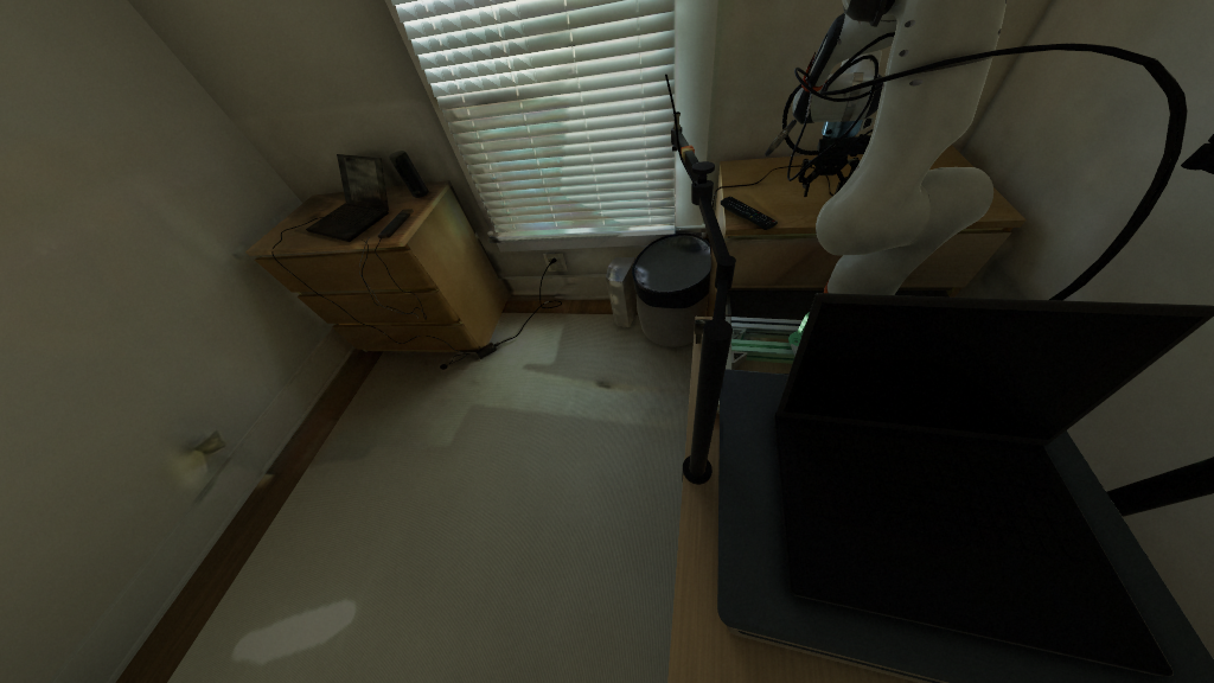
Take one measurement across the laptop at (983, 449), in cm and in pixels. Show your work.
Physical size ~ 37.3 cm
Edges: (963, 633), (1001, 299)
Size in pixels = sqrt((1001 - 963)**2 + (633 - 299)**2) = 336 px
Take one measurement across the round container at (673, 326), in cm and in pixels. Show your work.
Physical size ~ 33.1 cm
Edges: (638, 314), (706, 310)
Size in pixels = sqrt((706 - 638)**2 + (314 - 310)**2) = 68 px
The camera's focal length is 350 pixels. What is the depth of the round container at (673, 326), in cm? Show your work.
Depth = focal length * physical size / size in pixels = 350 * 33.1 / 68 = 170.4 cm
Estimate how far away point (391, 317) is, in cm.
180.7
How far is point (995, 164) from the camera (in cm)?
118.9
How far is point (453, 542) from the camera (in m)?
1.39
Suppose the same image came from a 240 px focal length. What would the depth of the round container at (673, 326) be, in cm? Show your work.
Depth = focal length * physical size / size in pixels = 240 * 33.1 / 68 = 116.8 cm
